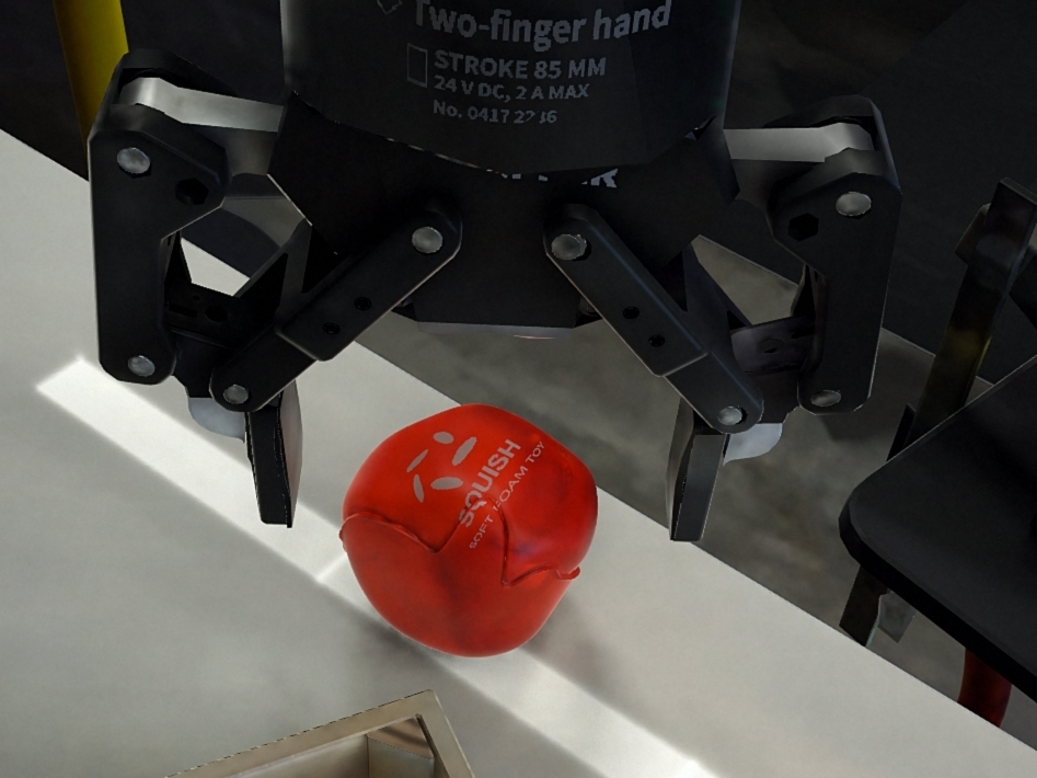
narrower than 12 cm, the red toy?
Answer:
yes
